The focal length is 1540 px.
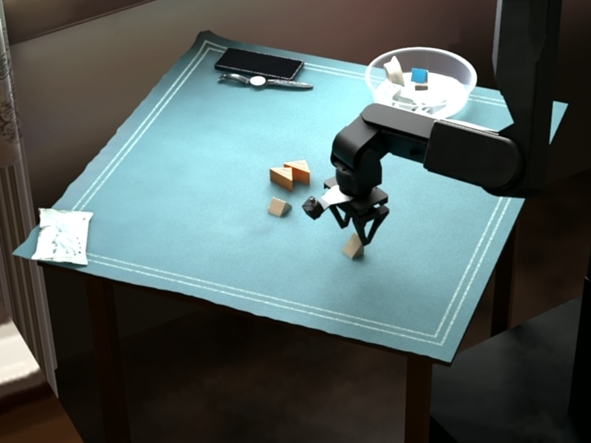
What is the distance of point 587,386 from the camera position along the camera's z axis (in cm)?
296.3

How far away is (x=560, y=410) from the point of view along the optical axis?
3066 millimetres

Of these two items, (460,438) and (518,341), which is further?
(518,341)

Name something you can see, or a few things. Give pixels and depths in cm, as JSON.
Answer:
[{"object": "black phone", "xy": [283, 68], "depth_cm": 316.1}, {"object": "white sachet", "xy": [68, 231], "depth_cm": 273.5}, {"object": "white dish", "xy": [393, 67], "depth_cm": 307.9}, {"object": "wristwatch", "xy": [253, 82], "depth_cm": 312.5}, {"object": "triangular prism", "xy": [279, 209], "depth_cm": 278.3}, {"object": "beige wedge", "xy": [356, 244], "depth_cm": 268.5}]

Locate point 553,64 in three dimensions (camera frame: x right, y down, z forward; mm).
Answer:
(402, -245, 2402)

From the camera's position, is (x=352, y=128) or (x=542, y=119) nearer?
(x=542, y=119)

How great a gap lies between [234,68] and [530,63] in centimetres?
93.9

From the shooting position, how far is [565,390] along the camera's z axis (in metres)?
3.110

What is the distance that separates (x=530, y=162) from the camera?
7.770 feet

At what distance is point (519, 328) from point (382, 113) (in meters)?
0.896

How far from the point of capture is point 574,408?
3.030 metres

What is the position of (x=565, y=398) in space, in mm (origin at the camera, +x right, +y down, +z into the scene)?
(541, 355, 3093)

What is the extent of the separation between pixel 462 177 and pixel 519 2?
28.5cm

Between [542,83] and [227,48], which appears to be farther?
[227,48]

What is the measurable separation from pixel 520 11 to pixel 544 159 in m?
0.233

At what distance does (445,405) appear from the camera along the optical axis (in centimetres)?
308.2

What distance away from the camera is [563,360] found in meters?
3.180

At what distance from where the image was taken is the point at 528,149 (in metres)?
2.365
